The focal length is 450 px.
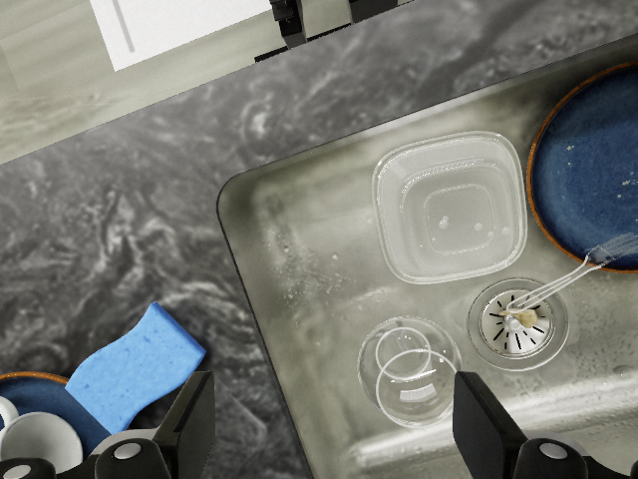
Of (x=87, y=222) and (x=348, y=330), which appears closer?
(x=87, y=222)

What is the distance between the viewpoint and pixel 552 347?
54.2 centimetres

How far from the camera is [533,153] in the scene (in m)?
0.470

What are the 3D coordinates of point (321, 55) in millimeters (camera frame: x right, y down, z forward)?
(2, -154, 374)

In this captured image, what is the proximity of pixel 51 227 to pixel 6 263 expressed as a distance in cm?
6.6

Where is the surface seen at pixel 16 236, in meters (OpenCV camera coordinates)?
(-0.298, -0.003, 0.439)

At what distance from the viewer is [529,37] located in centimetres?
35.1

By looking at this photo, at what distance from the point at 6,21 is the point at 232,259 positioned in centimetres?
137.3

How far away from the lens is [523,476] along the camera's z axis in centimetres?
8.1

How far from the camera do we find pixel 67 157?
41.8 cm

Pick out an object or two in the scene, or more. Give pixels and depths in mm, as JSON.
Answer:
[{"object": "sink drain strainer", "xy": [508, 337], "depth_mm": 563}, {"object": "food scrap", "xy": [531, 316], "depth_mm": 550}, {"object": "clear plastic fork", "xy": [602, 251], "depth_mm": 472}, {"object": "clear round container", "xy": [401, 363], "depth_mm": 555}, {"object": "clear square plastic container", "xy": [449, 209], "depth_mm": 461}, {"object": "blue sponge", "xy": [118, 388], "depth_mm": 409}]

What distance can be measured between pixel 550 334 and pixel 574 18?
1.174ft

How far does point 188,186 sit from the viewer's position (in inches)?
16.05

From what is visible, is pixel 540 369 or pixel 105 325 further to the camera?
pixel 540 369

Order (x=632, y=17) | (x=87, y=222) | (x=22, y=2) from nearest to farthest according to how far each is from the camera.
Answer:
(x=632, y=17), (x=87, y=222), (x=22, y=2)

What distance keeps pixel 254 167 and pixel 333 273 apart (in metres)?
0.197

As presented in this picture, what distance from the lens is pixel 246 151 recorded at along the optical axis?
1.297 feet

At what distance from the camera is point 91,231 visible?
0.428 metres
